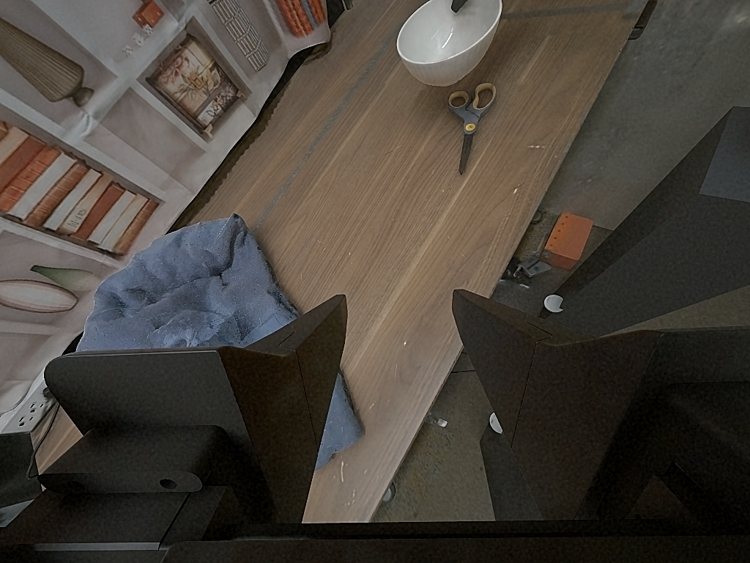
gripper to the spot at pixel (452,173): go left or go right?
Right
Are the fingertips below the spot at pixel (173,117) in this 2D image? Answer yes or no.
Yes
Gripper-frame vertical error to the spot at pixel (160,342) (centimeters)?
Down: 13.5cm
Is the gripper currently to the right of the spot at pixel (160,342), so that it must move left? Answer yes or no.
Yes
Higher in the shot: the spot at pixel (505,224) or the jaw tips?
The spot at pixel (505,224)
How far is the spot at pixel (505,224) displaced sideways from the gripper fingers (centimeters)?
Right: 17.2cm
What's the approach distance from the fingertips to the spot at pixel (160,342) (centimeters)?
Approximately 14.8cm
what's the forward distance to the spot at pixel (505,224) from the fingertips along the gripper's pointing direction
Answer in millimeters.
Approximately 264mm
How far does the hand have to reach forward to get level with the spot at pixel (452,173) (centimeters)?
Approximately 35.9cm
